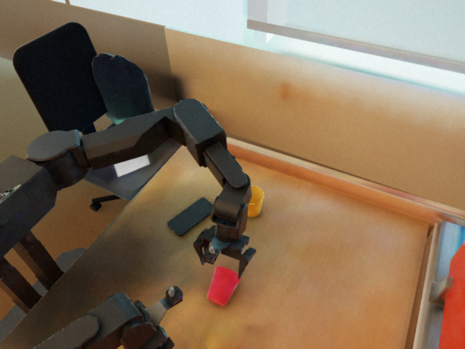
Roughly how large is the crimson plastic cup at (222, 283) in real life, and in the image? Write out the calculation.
True size ≈ 10.0 cm
Endpoints: (213, 302), (230, 269)
Size in the image = √((230 − 213)² + (302 − 269)²) = 37 px
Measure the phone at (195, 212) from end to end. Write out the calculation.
True size ≈ 15.9 cm
Endpoints: (172, 230), (210, 202)
Size in the image = √((210 − 172)² + (230 − 202)²) = 47 px
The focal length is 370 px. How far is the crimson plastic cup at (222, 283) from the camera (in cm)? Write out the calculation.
Depth = focal length × true size / size in the image = 370 × 10.0 / 37 = 100.0 cm
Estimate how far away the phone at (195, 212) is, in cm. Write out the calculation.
Depth = focal length × true size / size in the image = 370 × 15.9 / 47 = 125.2 cm
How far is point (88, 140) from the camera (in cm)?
94.9
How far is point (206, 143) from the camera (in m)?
0.918
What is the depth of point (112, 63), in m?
1.718
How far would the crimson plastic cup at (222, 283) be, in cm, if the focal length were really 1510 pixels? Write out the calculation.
Depth = focal length × true size / size in the image = 1510 × 10.0 / 37 = 408.1 cm
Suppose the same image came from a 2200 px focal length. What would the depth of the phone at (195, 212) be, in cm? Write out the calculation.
Depth = focal length × true size / size in the image = 2200 × 15.9 / 47 = 744.3 cm
